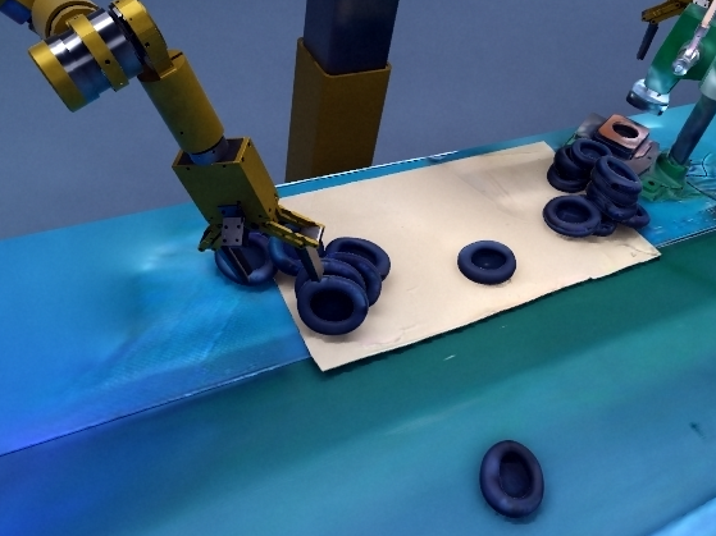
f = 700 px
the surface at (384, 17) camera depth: 1.40 m
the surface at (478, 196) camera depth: 1.25 m
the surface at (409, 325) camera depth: 1.02 m
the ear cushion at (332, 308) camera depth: 0.98 m
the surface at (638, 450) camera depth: 0.94 m
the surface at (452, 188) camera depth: 1.25 m
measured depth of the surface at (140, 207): 2.15 m
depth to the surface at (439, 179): 1.26 m
